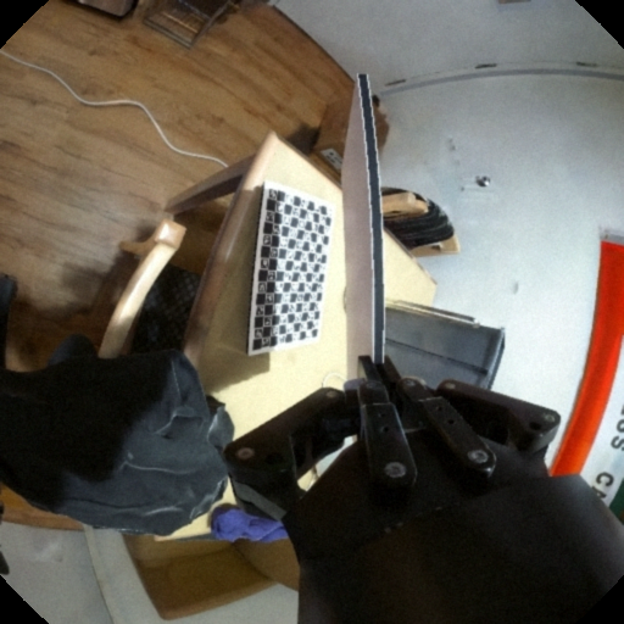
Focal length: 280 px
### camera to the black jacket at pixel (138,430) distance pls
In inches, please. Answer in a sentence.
The camera sees the black jacket at pixel (138,430) at a depth of 8.5 inches.

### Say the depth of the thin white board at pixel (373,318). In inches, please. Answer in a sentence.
Relative to the camera, the thin white board at pixel (373,318) sits at a depth of 5.7 inches.

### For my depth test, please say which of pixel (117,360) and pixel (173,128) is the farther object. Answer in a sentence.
Looking at pixel (117,360) and pixel (173,128), the one further back is pixel (173,128).

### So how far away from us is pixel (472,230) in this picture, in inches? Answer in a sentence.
Seen from the camera, pixel (472,230) lies at a depth of 40.7 inches.

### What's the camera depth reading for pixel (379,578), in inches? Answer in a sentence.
Pixel (379,578) has a depth from the camera of 1.1 inches.

